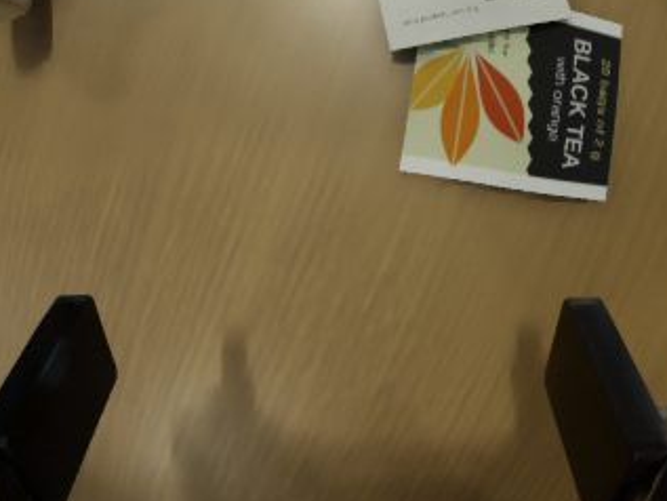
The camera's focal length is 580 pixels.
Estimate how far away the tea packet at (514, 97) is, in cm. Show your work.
True size ≈ 4.9 cm
Edges: (502, 187), (525, 25)
Size in the image = √((525 − 502)² + (187 − 25)²) = 164 px
Distance = focal length × true size ÷ size in the image = 580 × 4.9 ÷ 164 = 17.3 cm
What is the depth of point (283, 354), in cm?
18.1
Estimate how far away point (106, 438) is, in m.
0.191
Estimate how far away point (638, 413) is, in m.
0.072
